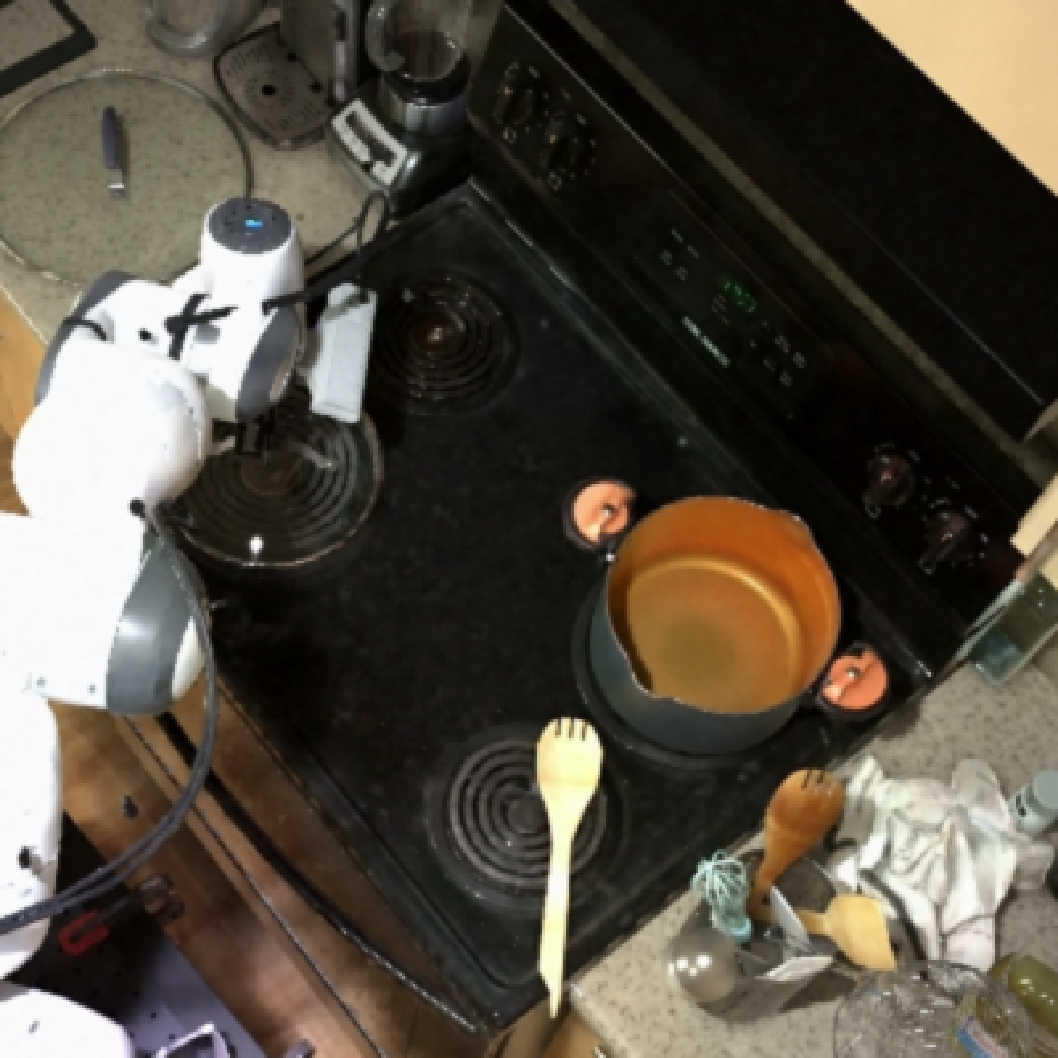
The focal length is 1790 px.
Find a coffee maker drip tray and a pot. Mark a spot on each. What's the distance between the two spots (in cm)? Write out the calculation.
Coffee maker drip tray: pixel (265, 83), depth ~ 210.8 cm
Pot: pixel (702, 583), depth ~ 182.3 cm
Difference in the image plane ~ 75.4 cm
Depth difference = 210.8 - 182.3 = 28.5 cm
Distance = sqrt(difference in the image plane**2 + depth difference**2) = sqrt(75.4**2 + 28.5**2) = 80.6 cm
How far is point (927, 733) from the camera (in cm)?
183.2
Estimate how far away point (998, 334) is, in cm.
98.9
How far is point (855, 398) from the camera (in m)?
1.656
